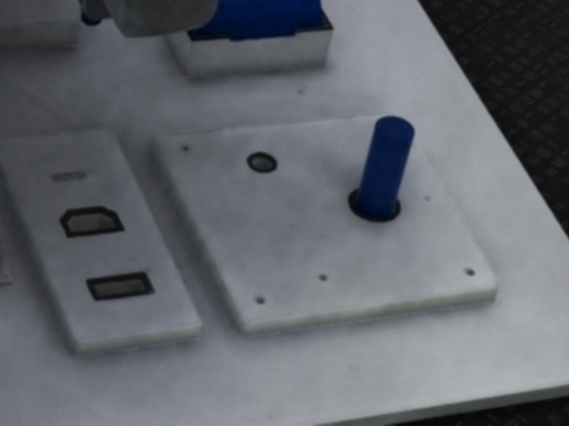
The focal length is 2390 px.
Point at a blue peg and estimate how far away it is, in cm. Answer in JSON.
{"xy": [383, 196], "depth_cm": 95.8}
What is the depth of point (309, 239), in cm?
94.5
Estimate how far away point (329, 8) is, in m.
1.083
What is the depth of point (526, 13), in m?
1.125
